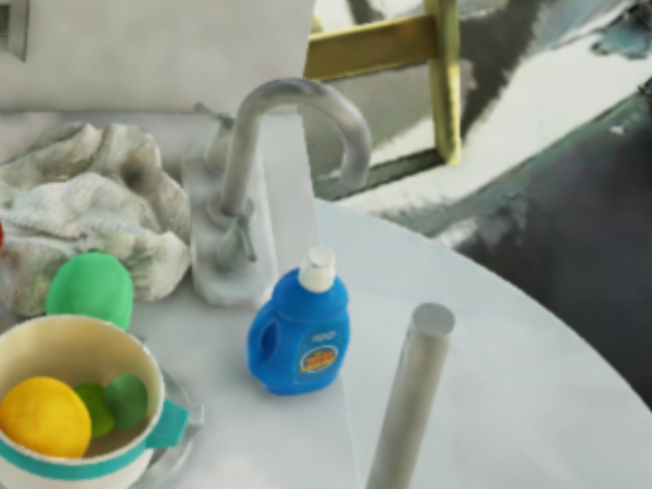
**Question:** Which is at a greater distance from the camera, the surface at <363, 59> or the blue bottle near <290, 352>?
**Answer:** Looks like the surface at <363, 59>.

**Question:** Which is at a greater distance from the camera, the surface at <251, 12> or the surface at <425, 32>?
**Answer:** Looks like the surface at <425, 32>.

**Question:** Find the depth of the surface at <293, 195>.
**Answer:** 1.89 m or so.

